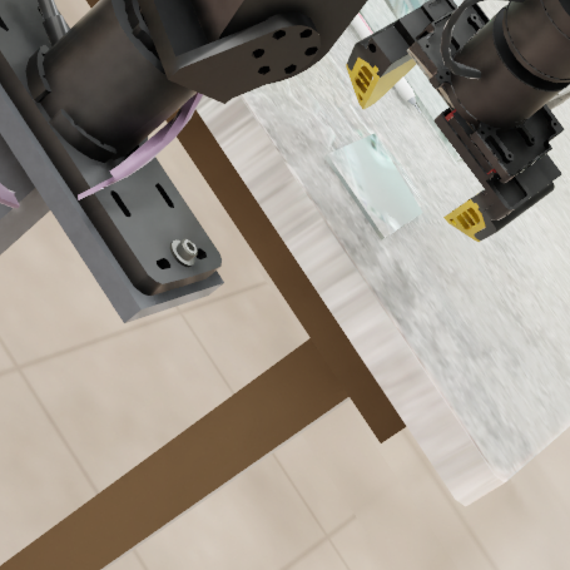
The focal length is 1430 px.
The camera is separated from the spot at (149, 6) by 655 mm.
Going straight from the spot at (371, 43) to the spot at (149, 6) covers 227 mm.
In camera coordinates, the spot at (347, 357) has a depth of 950 mm.
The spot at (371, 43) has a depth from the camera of 850 mm.
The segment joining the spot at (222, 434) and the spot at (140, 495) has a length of 93 mm.
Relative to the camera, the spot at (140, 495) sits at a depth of 1103 mm.
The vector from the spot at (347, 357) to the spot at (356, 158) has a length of 132 mm.
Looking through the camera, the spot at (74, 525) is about 1137 mm away.
